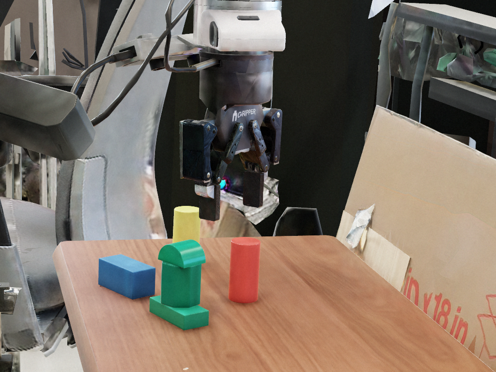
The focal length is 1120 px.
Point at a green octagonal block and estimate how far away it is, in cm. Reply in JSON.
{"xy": [177, 282], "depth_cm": 104.2}
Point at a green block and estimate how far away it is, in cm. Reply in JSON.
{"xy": [168, 313], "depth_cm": 105.0}
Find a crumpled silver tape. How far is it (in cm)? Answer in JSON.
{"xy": [357, 230], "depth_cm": 134.5}
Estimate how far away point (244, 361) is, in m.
0.966
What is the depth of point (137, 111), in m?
1.790
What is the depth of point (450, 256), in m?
1.130
